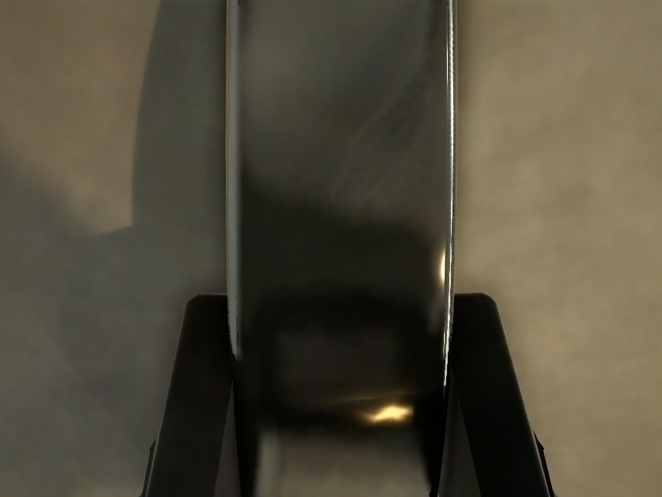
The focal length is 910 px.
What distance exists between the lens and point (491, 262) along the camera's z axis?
12.1 cm

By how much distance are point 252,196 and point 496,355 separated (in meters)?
0.031

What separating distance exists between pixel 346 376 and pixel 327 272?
0.037 feet

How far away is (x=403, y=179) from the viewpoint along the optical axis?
0.087m

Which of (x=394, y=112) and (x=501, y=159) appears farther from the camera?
(x=501, y=159)

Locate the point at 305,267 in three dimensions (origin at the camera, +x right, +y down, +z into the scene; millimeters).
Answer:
(-2, 2, 89)

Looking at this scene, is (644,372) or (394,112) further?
(644,372)

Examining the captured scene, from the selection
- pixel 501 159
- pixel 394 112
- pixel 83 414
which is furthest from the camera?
pixel 83 414

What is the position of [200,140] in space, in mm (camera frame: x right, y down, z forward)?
(-16, -13, 111)

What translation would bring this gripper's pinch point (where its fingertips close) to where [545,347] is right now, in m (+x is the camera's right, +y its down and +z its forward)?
(0.029, 0.001, 0.016)

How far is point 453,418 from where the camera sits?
3.74 inches

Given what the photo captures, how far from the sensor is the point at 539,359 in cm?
12.9

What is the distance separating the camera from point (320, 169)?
87 mm

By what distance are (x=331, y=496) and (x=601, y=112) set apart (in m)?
0.055

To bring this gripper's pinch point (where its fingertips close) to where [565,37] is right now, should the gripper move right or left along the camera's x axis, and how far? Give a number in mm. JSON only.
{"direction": "right", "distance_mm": 26}

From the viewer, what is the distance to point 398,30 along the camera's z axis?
8.7 centimetres

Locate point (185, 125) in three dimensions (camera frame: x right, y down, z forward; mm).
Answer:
(-17, -15, 110)

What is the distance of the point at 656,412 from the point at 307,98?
0.080m

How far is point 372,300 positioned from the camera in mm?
90

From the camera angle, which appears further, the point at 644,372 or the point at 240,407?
the point at 644,372

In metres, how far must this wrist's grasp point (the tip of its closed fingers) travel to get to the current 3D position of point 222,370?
0.022

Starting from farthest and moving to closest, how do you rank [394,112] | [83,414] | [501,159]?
1. [83,414]
2. [501,159]
3. [394,112]

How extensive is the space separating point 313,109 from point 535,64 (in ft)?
0.109

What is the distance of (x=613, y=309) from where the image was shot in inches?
4.92

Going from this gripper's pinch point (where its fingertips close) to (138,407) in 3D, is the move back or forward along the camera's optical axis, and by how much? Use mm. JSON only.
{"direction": "forward", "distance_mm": 22}

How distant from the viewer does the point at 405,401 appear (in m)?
0.094
